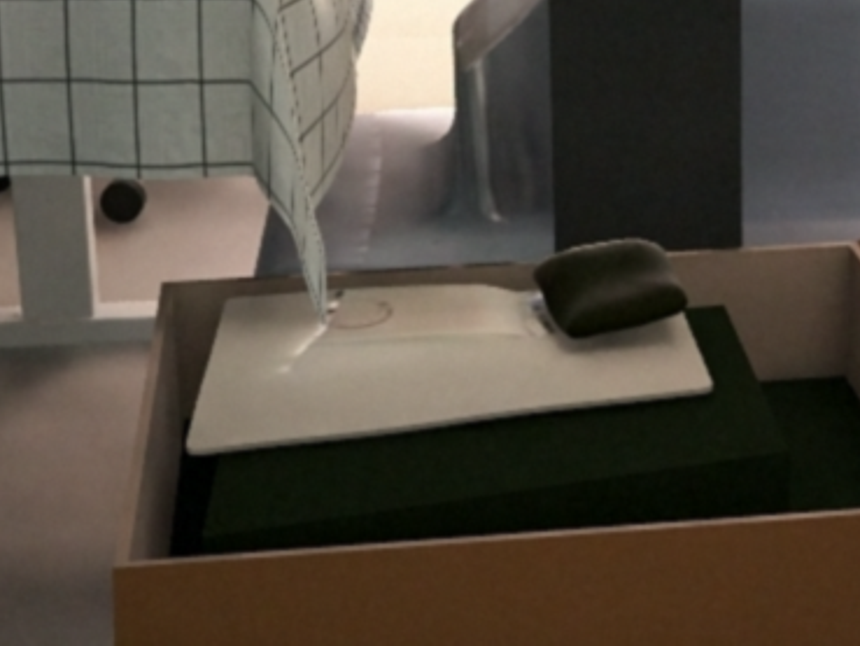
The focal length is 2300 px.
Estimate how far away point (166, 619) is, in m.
1.014
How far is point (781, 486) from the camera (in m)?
1.137
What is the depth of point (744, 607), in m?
1.039
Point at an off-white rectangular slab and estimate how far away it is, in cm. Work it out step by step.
Pixel: (332, 385)
Edges: (205, 377), (687, 324)
Size in the image = sqrt((687 - 205)^2 + (377 - 324)^2) = 485 px
Physical size ≈ 27.0 cm
Distance = focal length * physical size / size in the image = 2300 * 27.0 / 485 = 128.0 cm
